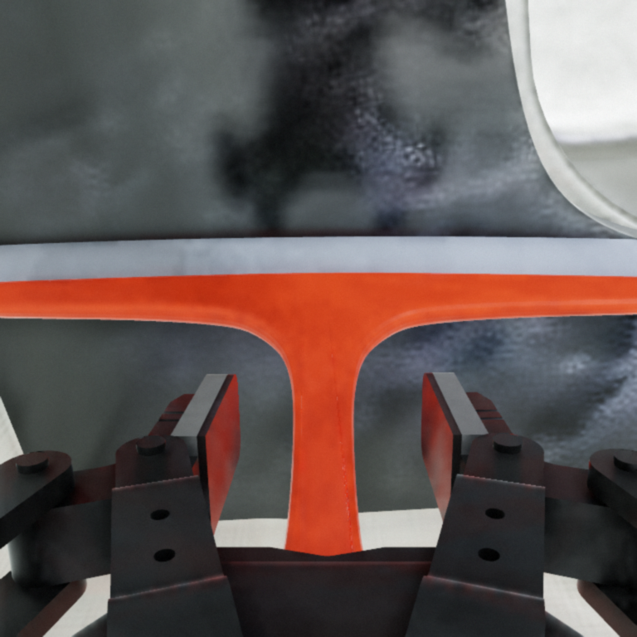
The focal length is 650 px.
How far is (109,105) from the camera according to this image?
20.3cm

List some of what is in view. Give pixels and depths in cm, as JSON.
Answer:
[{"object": "orange squeegee", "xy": [331, 277], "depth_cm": 20.2}]

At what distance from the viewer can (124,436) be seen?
257 millimetres

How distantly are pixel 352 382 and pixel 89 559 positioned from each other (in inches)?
3.32

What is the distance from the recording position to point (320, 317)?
190 millimetres

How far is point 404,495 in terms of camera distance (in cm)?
26.8

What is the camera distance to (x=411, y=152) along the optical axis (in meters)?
0.21

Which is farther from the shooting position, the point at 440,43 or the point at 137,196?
the point at 137,196

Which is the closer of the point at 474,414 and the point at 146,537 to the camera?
the point at 146,537

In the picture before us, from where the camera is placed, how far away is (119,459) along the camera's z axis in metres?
0.11

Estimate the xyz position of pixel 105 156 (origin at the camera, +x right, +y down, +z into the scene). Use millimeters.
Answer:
(-69, -52, 210)

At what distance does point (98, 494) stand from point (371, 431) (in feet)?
0.52

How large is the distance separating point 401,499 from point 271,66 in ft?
0.57

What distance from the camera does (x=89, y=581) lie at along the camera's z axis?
9.91 inches

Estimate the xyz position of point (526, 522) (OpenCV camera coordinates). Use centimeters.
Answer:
(2.6, 2.5, 8.1)

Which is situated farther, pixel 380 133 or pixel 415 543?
pixel 415 543

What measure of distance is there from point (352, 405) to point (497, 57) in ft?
0.37

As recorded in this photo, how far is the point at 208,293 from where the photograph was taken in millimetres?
199
